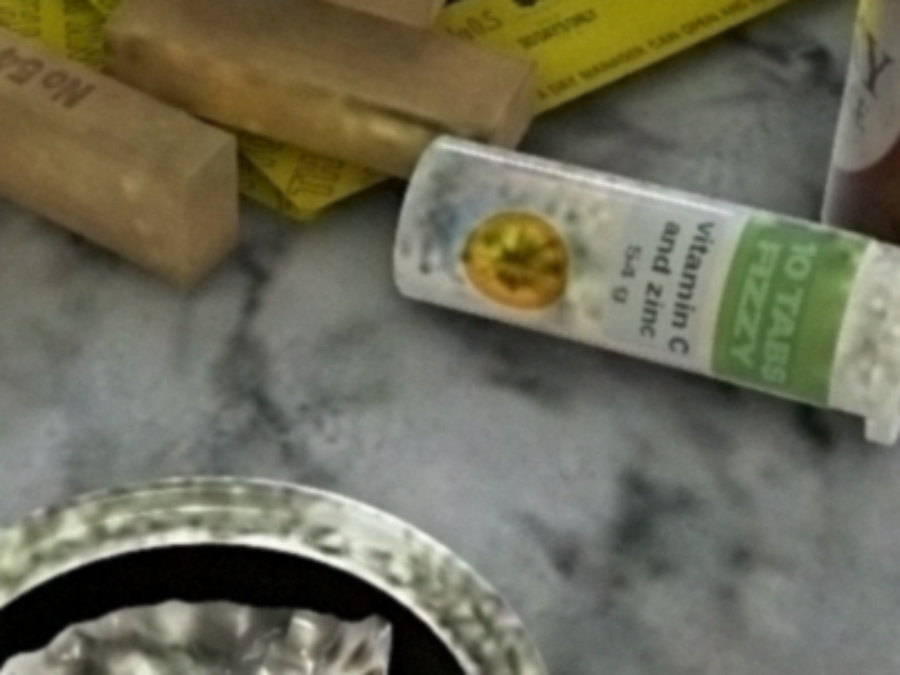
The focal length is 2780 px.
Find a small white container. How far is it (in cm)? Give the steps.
Pixel: (547, 246)
Edge pixels: (401, 209), (843, 321)
Apparent size = √((843 − 401)² + (321 − 209)²) = 456 px
Physical size ≈ 7.5 cm
Depth = focal length × physical size / apparent size = 2780 × 7.5 / 456 = 45.7 cm
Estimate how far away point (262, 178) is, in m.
0.50
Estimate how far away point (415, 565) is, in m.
0.36
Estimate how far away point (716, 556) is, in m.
0.44
